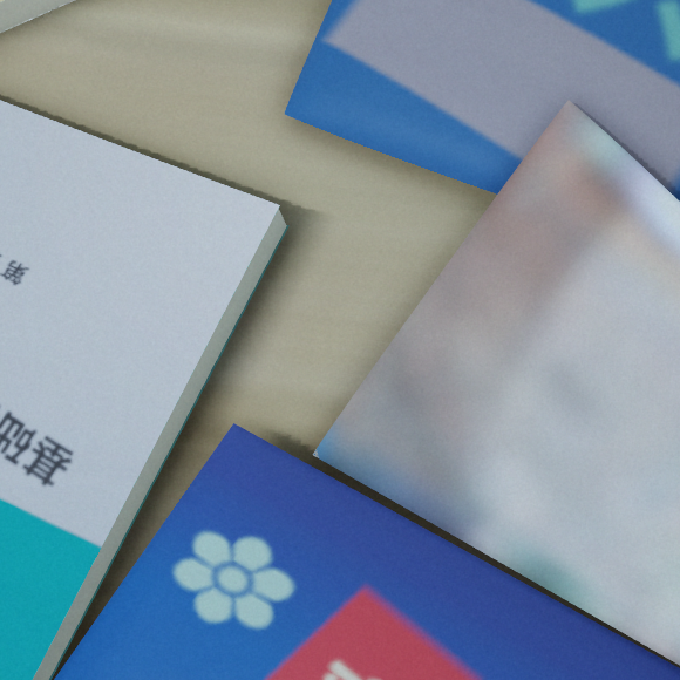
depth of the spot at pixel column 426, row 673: 79 centimeters
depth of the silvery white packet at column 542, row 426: 81 centimeters
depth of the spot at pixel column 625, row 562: 79 centimeters
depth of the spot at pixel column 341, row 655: 79 centimeters
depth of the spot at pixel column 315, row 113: 86 centimeters
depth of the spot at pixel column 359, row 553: 80 centimeters
